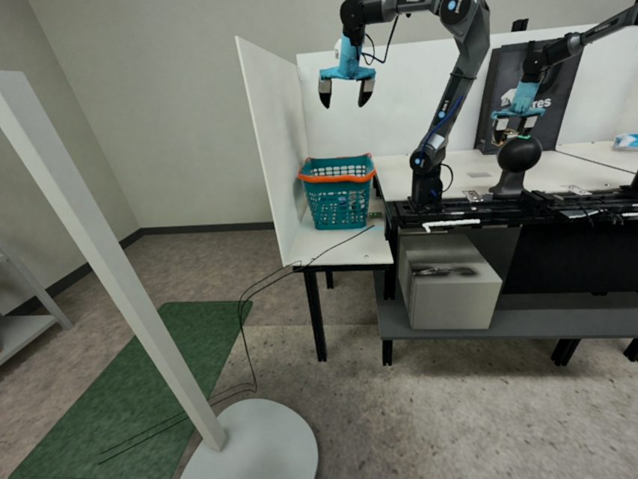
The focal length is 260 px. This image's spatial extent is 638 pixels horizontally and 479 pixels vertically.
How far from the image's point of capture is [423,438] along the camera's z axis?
0.895m

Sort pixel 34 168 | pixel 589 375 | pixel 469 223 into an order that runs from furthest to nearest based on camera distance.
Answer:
pixel 589 375, pixel 469 223, pixel 34 168

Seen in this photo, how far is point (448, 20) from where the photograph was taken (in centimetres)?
46.8

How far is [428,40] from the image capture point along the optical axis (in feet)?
5.515

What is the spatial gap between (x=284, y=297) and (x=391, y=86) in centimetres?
127.8

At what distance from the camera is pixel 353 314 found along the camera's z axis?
1.448 meters

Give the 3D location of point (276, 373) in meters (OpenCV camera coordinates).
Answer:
(-0.184, 0.609, 1.194)

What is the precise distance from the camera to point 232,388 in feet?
3.807

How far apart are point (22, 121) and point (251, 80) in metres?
0.383

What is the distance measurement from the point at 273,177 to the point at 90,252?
0.413m

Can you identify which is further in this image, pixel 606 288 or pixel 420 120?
pixel 420 120

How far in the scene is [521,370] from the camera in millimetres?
1048

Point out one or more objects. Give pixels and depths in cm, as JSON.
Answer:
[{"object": "round black ball", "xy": [514, 154], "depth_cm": 61.8}, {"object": "pale storage box", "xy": [463, 299], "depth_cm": 74.3}, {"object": "teal basket", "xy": [358, 184], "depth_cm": 83.6}, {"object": "white floor stand", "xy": [276, 446], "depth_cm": 90.4}]

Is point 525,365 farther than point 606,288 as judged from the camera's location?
Yes

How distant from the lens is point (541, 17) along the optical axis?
60.91 inches

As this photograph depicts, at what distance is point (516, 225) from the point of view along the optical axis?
4.314 ft

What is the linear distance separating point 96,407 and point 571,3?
3331 mm

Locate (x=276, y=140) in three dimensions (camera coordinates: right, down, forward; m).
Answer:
(-0.116, -0.284, 0.753)
